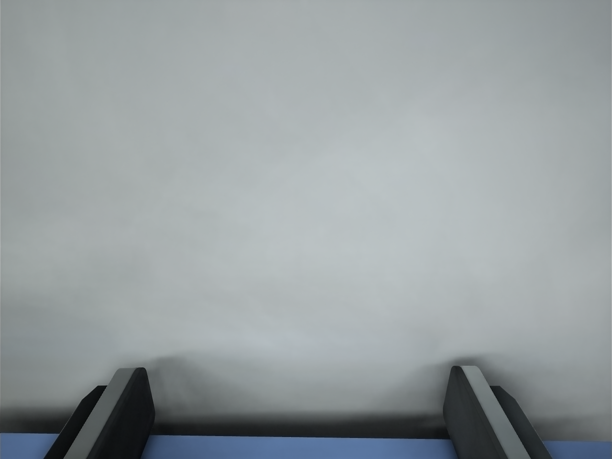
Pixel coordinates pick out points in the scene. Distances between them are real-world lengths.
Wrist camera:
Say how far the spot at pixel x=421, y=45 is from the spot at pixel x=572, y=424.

133 millimetres.

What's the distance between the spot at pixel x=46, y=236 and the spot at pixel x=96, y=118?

35 millimetres.

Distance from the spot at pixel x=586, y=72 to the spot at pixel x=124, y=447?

131 millimetres.

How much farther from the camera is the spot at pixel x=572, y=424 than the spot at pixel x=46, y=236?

33 millimetres.

